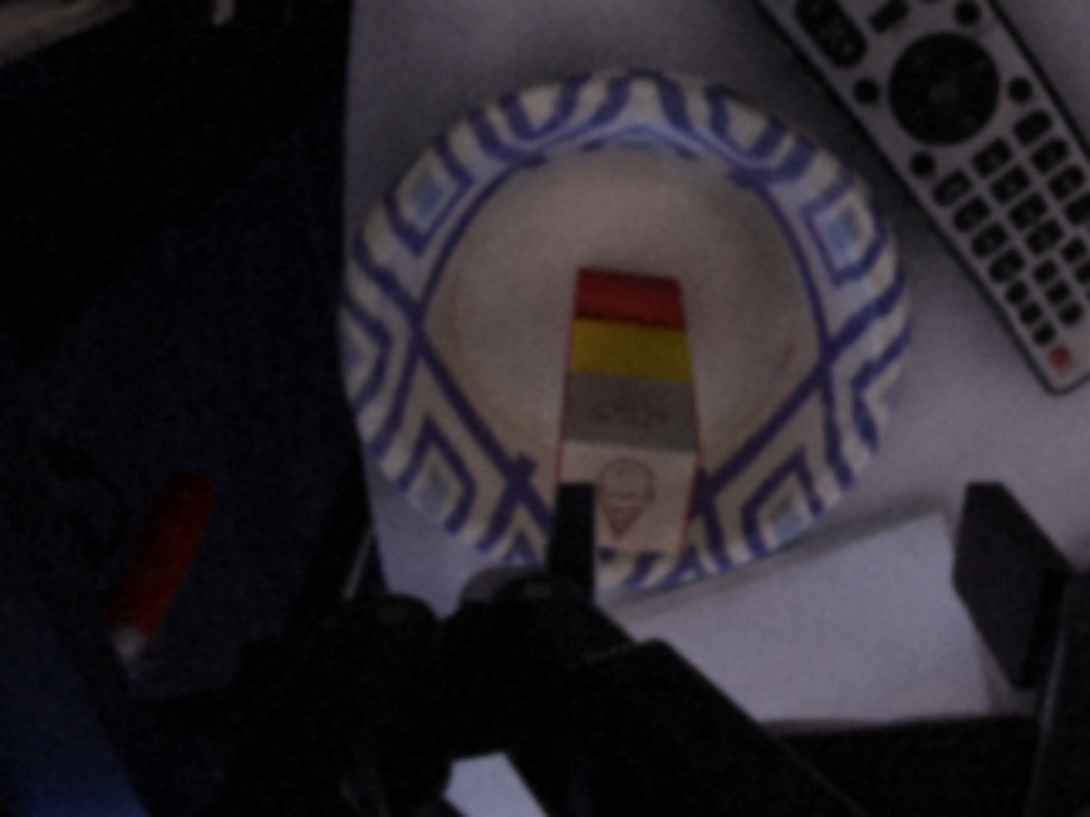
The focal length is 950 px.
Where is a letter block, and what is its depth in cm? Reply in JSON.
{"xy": [625, 447], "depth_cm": 19.5}
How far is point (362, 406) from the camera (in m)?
0.251
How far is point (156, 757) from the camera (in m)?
0.189
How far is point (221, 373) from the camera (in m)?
1.152
